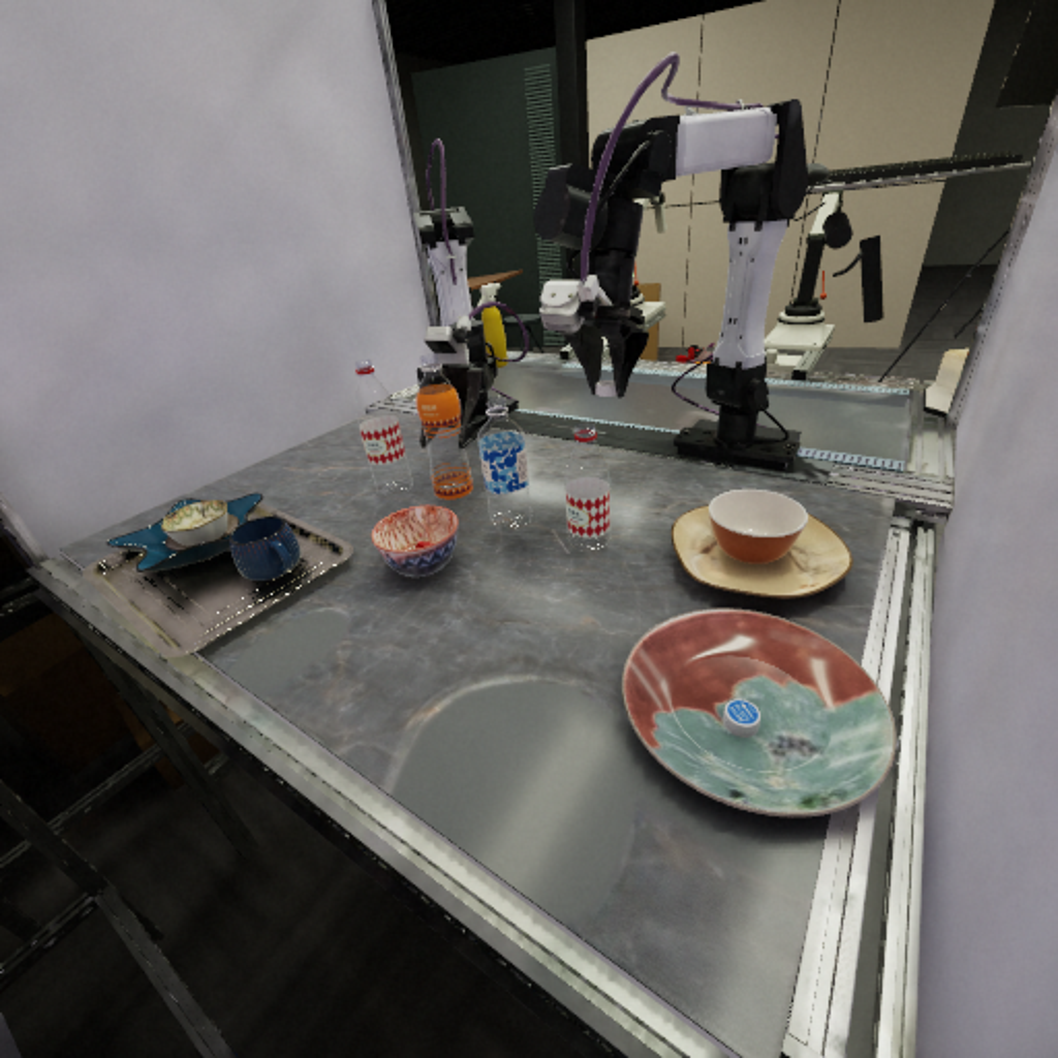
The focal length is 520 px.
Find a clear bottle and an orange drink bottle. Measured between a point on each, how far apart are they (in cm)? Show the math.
Clear bottle: pixel (579, 470), depth ≈ 64.9 cm
Orange drink bottle: pixel (443, 426), depth ≈ 76.5 cm
Difference in the image plane ≈ 20.4 cm
Depth difference = 76.5 − 64.9 = 11.6 cm
Total distance = √(difference in the image plane² + depth difference²) = √(20.4² + 11.6²) = 23.5 cm
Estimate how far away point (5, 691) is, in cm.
141.3
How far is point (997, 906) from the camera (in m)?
0.273
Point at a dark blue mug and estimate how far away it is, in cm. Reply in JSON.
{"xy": [267, 548], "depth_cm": 69.0}
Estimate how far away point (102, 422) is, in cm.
91.0
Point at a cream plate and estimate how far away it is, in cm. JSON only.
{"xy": [693, 546], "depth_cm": 68.0}
